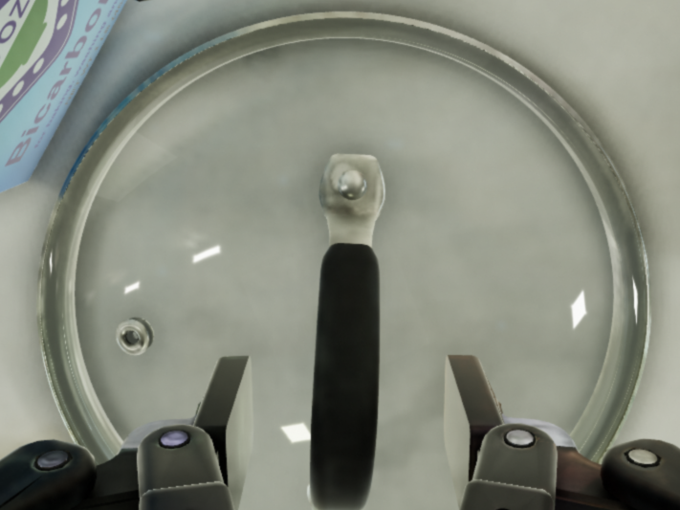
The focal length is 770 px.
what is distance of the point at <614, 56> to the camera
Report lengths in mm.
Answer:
207 millimetres
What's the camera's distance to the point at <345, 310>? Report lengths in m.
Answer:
0.160 metres
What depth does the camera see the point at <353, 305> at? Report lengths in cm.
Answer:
16.0 centimetres
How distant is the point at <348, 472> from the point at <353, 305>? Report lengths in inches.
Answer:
1.3 inches
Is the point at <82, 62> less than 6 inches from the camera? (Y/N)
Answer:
N
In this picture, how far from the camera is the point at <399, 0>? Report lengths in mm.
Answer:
204 millimetres
